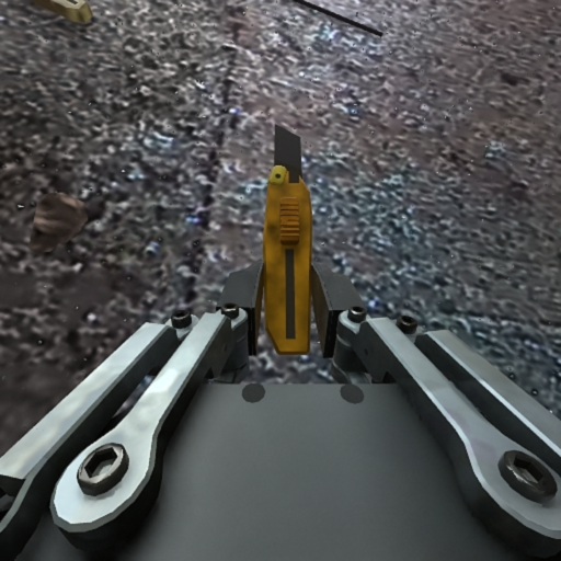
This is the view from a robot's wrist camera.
Question: what is distance of the surface at (438, 474) to the camera
Answer: 1.5 inches

Question: How far does the surface at (197, 554) lie from the point of view of this shot?
Answer: 1.2 inches

Question: Can you measure the surface at (272, 316) to the small brown scrap at (53, 222)?
Answer: 9.5 inches

Question: Quick one: depth of the surface at (530, 547)?
Answer: 1.1 inches

